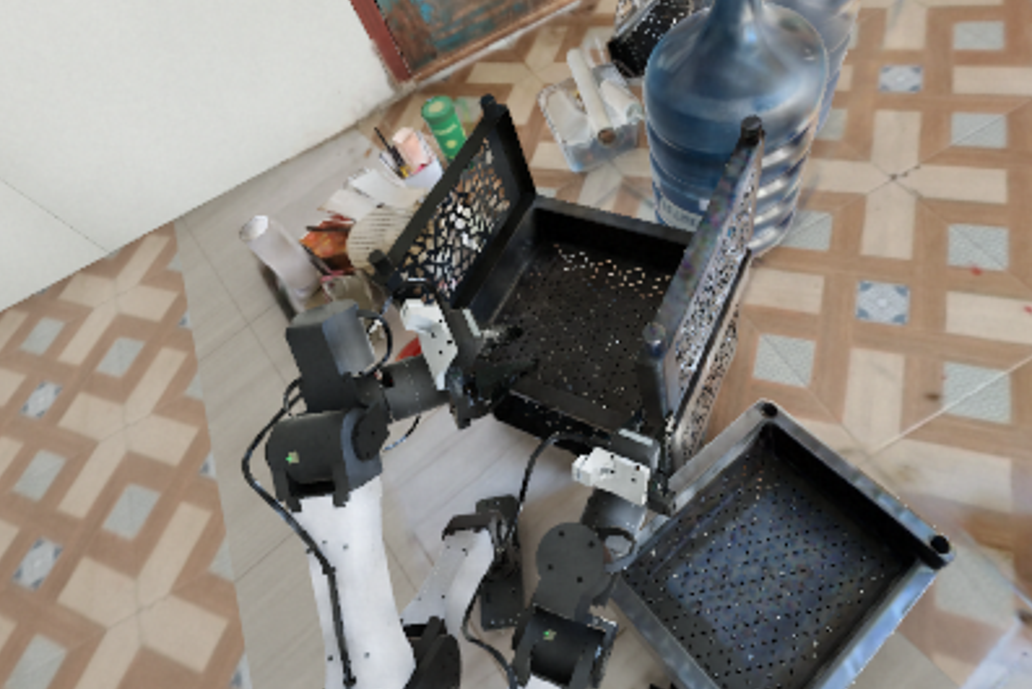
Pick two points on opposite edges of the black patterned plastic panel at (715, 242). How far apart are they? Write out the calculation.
Physical size ≈ 30.2 cm
Endpoints: (644, 405), (764, 132)
Size in the image = √((764 - 644)² + (405 - 132)²) = 298 px
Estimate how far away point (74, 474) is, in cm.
116.8
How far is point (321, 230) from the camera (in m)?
1.22
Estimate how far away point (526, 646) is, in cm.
49.2
